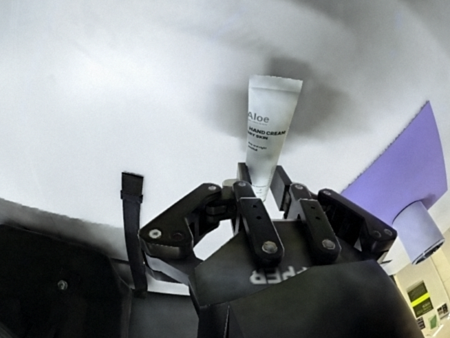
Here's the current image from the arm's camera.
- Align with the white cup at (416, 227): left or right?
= right
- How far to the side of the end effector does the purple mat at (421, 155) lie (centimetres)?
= right: 27.0
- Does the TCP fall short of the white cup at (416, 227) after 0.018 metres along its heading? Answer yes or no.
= Yes.
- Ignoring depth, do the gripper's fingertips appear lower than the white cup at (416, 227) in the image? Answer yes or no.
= No.
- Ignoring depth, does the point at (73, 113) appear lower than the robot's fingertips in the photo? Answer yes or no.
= No.
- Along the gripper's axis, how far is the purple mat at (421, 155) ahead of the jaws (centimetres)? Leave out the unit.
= 5.1
